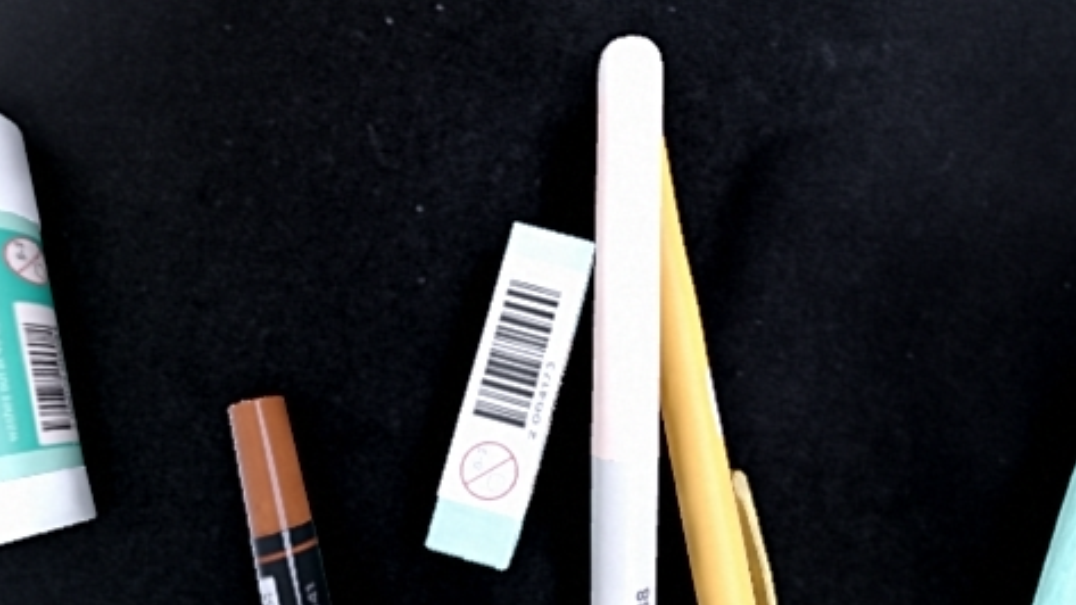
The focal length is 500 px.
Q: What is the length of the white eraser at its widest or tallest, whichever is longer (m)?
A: about 0.059 meters
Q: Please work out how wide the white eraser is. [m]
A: about 0.016 meters
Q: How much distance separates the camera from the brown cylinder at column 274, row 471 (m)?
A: about 0.093 meters
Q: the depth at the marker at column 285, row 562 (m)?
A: about 0.091 meters
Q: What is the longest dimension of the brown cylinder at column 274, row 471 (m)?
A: about 0.025 meters
